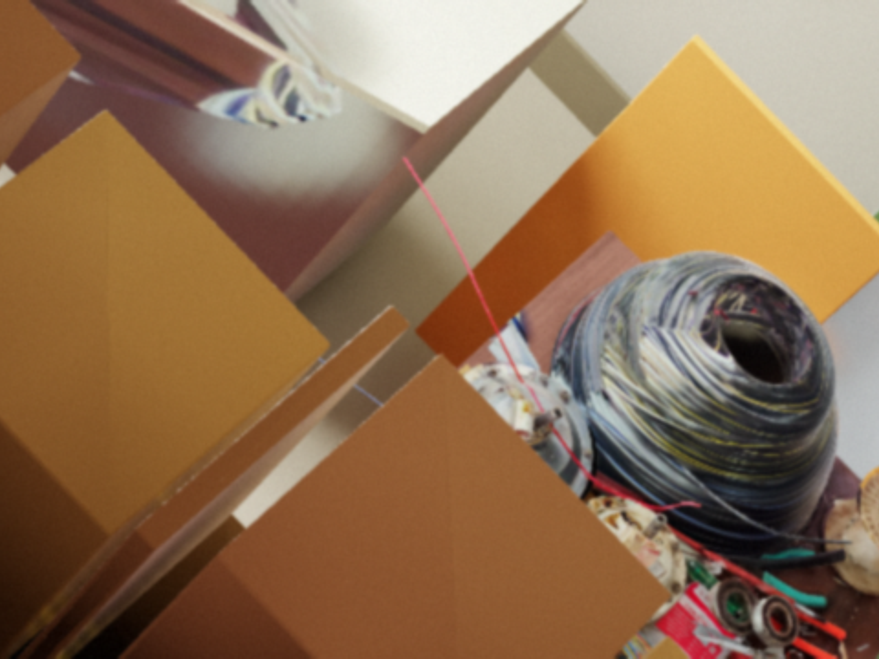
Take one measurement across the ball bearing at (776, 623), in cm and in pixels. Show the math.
Physical size ≈ 6.6 cm
Opposite edges: (776, 595), (776, 647)
Size in pixels = 647 − 595 = 52 px
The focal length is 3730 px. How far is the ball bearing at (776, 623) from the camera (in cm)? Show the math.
Depth = focal length × physical size / size in pixels = 3730 × 6.6 / 52 = 473.4 cm
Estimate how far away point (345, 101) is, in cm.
493.5
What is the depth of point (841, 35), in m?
5.59
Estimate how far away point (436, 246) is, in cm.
568.3
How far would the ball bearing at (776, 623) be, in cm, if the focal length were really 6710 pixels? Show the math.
Depth = focal length × physical size / size in pixels = 6710 × 6.6 / 52 = 851.7 cm
